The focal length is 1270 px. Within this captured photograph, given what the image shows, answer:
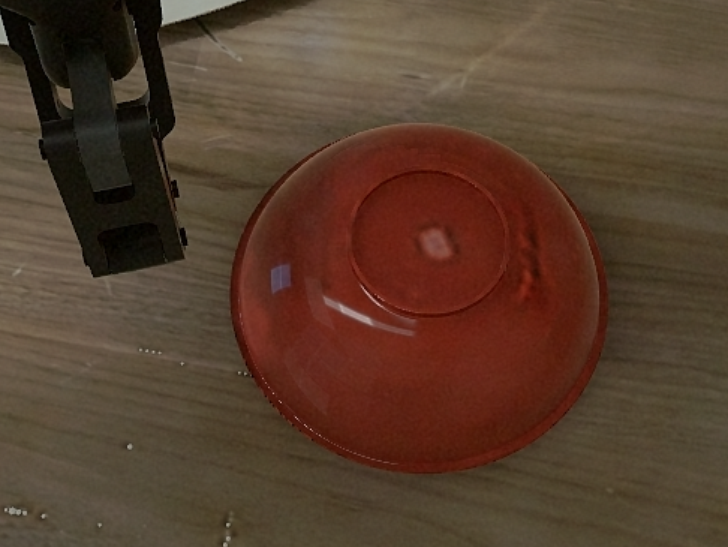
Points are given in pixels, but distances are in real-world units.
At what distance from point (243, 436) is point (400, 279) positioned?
0.312 feet

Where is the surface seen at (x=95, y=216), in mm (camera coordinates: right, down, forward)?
(-65, -14, 309)

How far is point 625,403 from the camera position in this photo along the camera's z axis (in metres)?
0.542

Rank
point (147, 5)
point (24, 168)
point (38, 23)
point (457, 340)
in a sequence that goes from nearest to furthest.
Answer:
1. point (38, 23)
2. point (147, 5)
3. point (457, 340)
4. point (24, 168)

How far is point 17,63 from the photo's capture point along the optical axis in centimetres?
60.4

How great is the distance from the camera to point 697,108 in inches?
23.78

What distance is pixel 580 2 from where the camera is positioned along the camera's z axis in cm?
62.8

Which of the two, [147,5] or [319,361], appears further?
[319,361]

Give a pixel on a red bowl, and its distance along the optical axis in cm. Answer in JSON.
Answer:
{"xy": [367, 261], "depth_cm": 51.2}

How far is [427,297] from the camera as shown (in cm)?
50.6

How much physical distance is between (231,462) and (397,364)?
0.276 ft

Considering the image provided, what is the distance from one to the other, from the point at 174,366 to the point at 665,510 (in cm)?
21.5

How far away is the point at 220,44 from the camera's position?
0.612 m

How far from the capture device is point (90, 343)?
1.794ft

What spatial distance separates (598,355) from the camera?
1.798 ft

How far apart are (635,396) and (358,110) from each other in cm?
18.5

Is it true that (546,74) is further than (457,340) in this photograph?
Yes

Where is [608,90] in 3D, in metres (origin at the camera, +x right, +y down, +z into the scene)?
(0.118, -0.088, 0.607)
